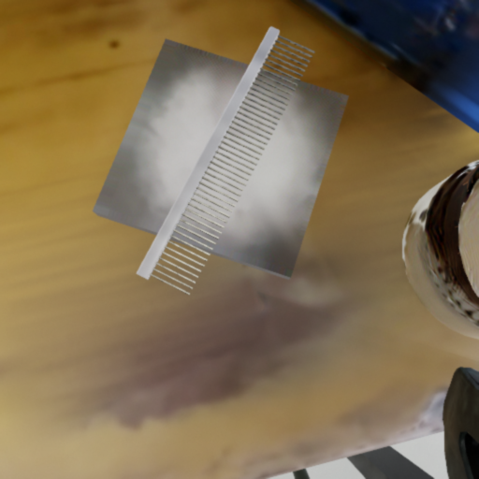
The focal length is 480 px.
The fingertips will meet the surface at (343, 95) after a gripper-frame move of 6.7cm right, 1.7cm up and 19.2cm forward.
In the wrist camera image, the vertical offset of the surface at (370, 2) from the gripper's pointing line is 6.2cm up.
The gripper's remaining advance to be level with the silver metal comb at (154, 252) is 13.3cm.
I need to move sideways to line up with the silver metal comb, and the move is 3.3cm left.
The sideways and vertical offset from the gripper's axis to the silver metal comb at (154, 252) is 3.3cm left and 4.4cm down.
